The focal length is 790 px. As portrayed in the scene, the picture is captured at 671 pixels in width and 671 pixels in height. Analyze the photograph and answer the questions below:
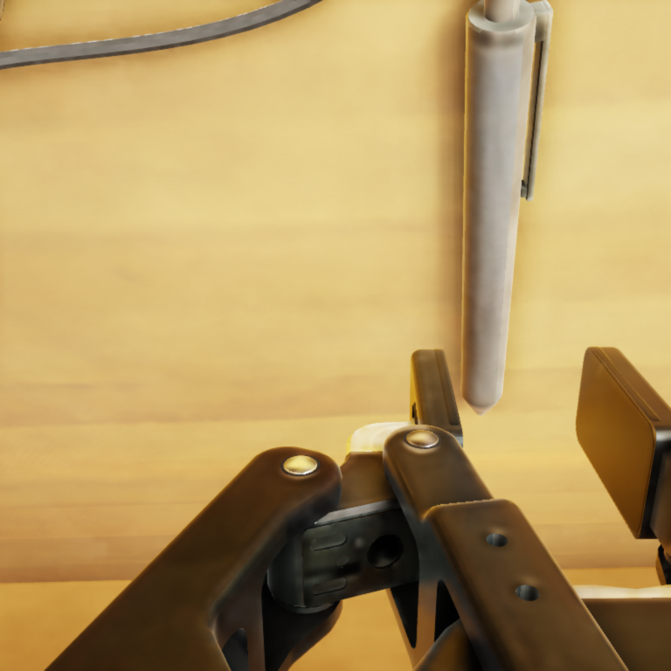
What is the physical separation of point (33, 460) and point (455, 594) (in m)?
0.23

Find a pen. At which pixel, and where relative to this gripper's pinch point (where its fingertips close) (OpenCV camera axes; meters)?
[487, 181], offset (-0.005, -0.042, -0.005)

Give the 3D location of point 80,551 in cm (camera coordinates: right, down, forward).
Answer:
(-11.2, 9.5, 34.7)

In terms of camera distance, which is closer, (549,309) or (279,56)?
(279,56)

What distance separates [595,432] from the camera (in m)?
0.16

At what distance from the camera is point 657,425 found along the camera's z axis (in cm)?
12.8

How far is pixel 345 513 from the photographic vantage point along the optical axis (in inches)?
4.45

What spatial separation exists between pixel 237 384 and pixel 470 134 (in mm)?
118

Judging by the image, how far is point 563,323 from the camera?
0.22 meters

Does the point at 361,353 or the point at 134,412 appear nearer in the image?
the point at 361,353

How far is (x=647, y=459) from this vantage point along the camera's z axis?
131 mm

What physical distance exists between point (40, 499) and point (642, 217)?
9.44 inches

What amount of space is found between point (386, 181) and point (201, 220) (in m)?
0.04

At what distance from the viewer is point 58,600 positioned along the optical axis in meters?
0.37

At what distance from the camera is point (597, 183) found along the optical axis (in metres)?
0.18

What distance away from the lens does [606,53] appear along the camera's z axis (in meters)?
0.15

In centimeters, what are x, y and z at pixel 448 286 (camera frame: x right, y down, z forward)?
(3.0, -1.3, 20.6)

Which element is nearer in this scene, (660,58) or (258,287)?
(660,58)
